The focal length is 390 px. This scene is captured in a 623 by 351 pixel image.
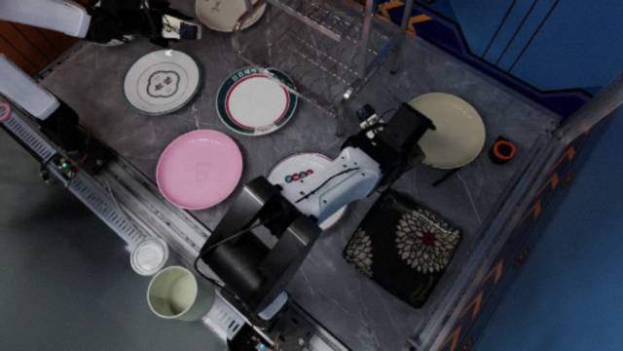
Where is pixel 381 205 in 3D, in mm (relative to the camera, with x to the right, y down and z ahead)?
(152, 65, 845)

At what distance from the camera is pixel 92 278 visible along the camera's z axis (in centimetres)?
83.1

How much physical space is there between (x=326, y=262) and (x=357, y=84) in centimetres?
37.9

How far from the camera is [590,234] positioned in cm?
52.1

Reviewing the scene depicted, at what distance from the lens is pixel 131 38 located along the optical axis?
103.5cm

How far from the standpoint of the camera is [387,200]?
2.787 feet

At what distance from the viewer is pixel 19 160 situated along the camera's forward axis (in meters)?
0.943

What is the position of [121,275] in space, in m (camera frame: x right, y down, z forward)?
(-0.407, 0.214, 0.831)

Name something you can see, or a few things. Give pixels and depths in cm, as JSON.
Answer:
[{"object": "white plate", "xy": [169, 88], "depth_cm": 99.4}, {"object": "dark plate", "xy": [422, 248], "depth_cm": 81.7}, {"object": "silver dish rack", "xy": [369, 20], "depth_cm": 65.6}, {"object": "whitish round container", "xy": [149, 251], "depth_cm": 77.9}, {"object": "pink plate", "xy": [197, 172], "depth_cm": 90.5}, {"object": "cream cup", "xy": [168, 298], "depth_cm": 79.8}]

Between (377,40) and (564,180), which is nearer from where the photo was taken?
(564,180)

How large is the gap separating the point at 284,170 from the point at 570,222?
21.81 inches

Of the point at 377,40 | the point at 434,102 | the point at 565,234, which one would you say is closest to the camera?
the point at 565,234

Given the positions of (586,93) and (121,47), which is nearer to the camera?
(586,93)

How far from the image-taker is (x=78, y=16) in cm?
73.1

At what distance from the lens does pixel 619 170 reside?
575 millimetres

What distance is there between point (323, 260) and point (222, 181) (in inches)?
11.53

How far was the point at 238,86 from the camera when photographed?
98.4cm

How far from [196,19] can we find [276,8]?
0.748 feet
